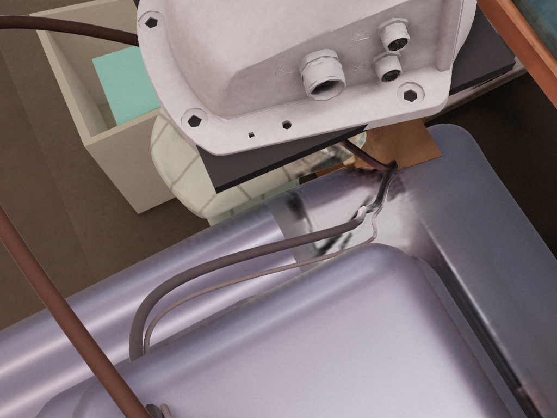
What depth does the camera see the surface at (134, 111) at? That's 36.6 inches.
Looking from the camera, how much further away is the surface at (146, 116) than the surface at (80, 332)? Roughly 24.1 inches.
Estimate the camera's range to the surface at (361, 78). Maybe 14.5 inches.
Okay, the surface at (243, 272) versus the surface at (150, 37): which one's closer to the camera? The surface at (150, 37), it seems.
the depth at the surface at (13, 365)? Estimated at 26.6 inches.
Not the pixel distance, the real one: how far is the surface at (80, 332) from the surface at (243, 272)? Close to 17.0 inches.
